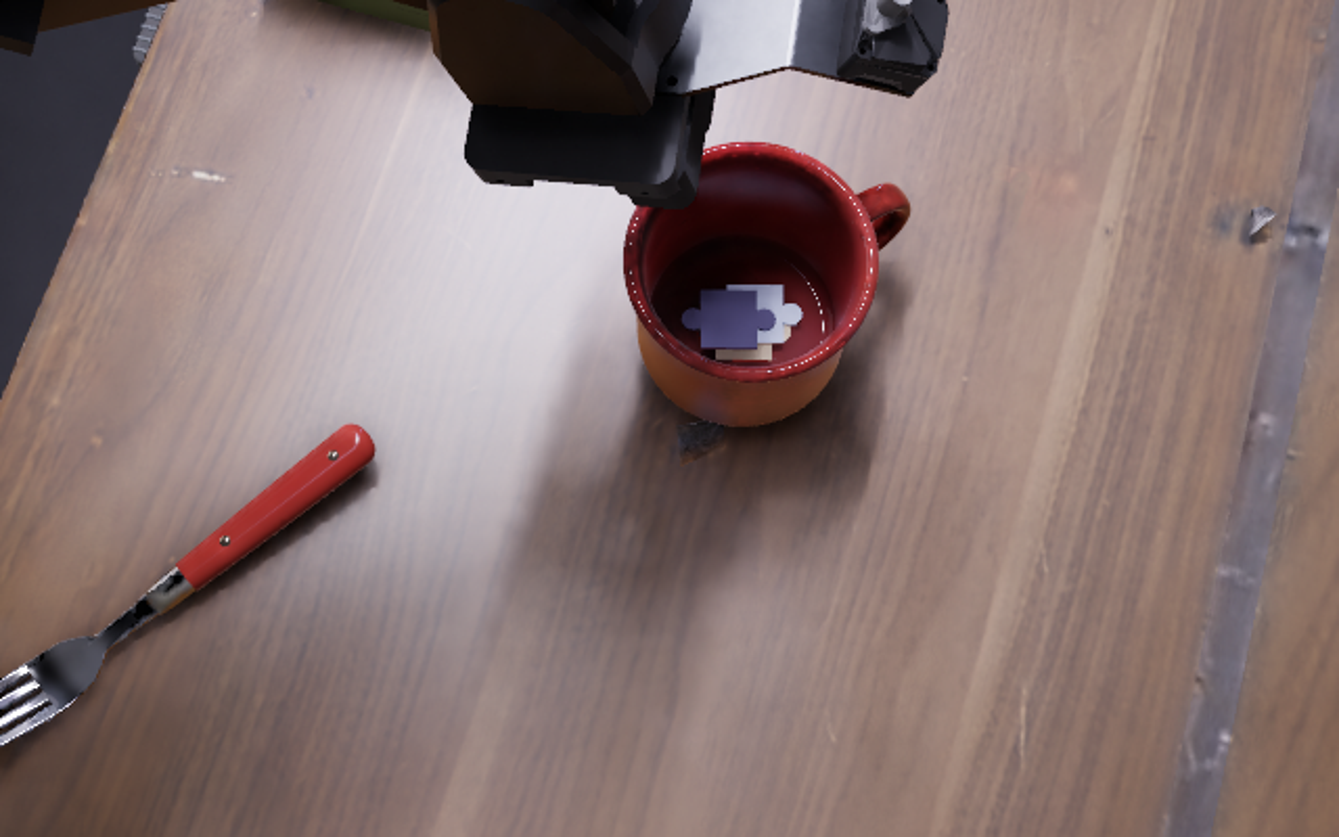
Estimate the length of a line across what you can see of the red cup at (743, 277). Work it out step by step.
Actual size ≈ 11.1 cm
Edges: (686, 412), (798, 150)
Size in pixels = sqrt((798 - 686)^2 + (412 - 150)^2) = 285 px
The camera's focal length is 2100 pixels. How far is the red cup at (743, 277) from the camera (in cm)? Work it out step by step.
Distance from the camera = focal length * actual size / size in pixels = 2100 * 11.1 / 285 = 81.8 cm
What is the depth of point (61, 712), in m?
0.784
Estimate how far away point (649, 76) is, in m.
0.592
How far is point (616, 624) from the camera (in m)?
0.797
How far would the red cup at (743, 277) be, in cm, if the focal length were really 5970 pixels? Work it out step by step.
Distance from the camera = focal length * actual size / size in pixels = 5970 * 11.1 / 285 = 232.5 cm
